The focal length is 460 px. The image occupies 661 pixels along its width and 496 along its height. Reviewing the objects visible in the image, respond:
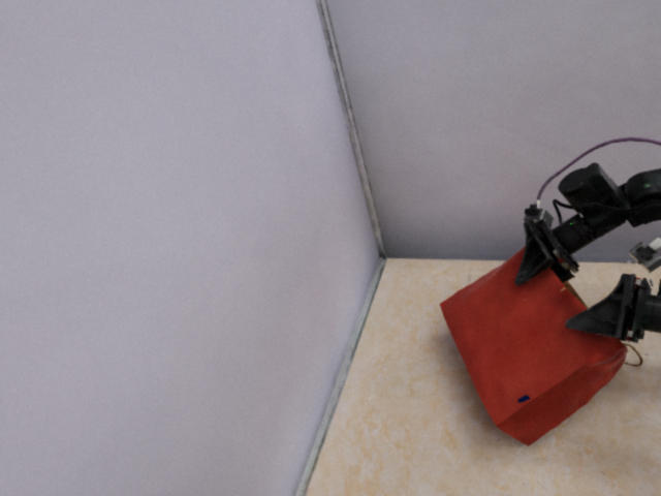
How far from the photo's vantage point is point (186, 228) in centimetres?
66.3

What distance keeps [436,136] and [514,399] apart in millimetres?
659

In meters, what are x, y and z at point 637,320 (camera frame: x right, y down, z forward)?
(0.465, 0.110, 0.698)

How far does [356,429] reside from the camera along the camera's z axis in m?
0.99

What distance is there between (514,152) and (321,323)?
0.63 meters

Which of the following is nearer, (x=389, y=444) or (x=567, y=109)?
(x=389, y=444)

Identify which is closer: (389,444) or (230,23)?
(230,23)

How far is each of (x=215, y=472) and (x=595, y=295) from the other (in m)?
0.93

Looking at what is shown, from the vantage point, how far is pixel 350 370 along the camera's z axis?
44.00 inches

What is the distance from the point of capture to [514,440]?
890 millimetres

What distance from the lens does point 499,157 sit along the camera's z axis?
115.6cm

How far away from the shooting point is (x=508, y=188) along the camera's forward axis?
1.20 metres

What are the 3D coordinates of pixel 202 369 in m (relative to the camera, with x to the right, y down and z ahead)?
(-0.192, 0.183, 0.696)

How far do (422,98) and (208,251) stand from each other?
2.273ft

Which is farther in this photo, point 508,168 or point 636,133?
point 508,168

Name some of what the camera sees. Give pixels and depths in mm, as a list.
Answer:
- red paper bag (528, 354): 822 mm

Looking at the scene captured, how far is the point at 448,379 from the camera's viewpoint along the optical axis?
40.54 inches

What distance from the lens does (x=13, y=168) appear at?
44.4 centimetres
